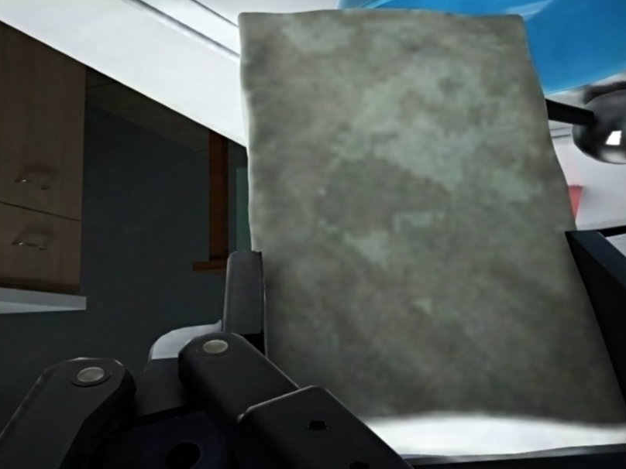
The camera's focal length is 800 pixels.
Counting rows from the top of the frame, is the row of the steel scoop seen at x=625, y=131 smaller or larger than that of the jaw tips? smaller
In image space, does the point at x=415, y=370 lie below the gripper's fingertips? yes
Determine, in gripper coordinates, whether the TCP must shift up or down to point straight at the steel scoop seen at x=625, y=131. down
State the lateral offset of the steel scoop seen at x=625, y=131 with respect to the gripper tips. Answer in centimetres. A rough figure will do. 16 centimetres to the right
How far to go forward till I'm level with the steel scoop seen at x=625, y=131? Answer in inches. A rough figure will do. ~10 inches
